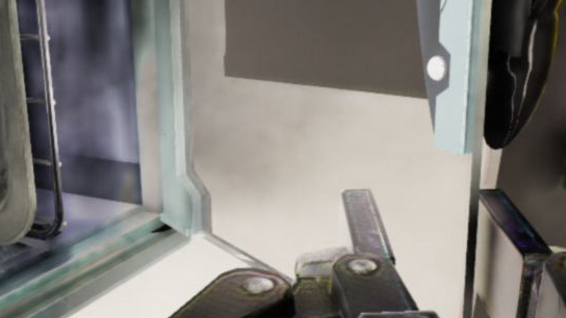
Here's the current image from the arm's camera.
the spot at pixel (2, 84) camera distance: 22 cm.
depth to the spot at pixel (169, 146): 27 cm.
direct distance the spot at pixel (234, 272)–the spot at pixel (169, 146): 15 cm.
estimated depth of the spot at pixel (234, 272): 13 cm.
the spot at pixel (547, 169) to the spot at pixel (159, 17) straight line: 85 cm.
range to the spot at pixel (159, 17): 26 cm.
